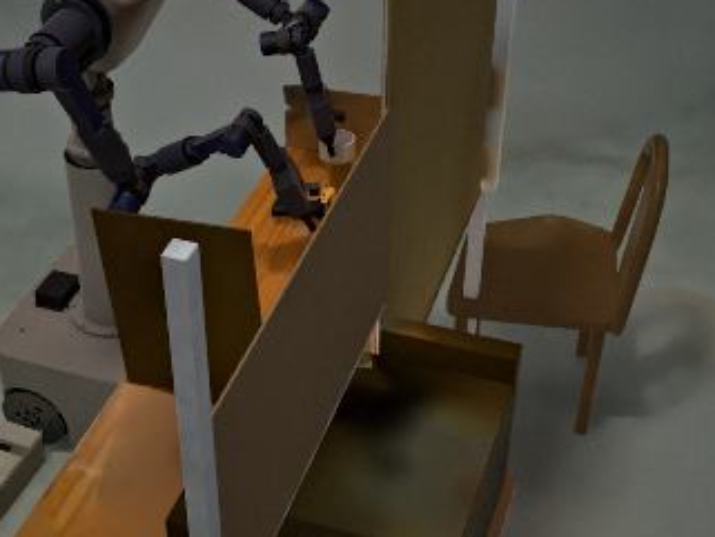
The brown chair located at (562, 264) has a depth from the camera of 3.5 m.
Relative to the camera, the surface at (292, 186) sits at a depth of 2.6 m.
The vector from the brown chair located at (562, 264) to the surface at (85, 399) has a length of 1.3 m.
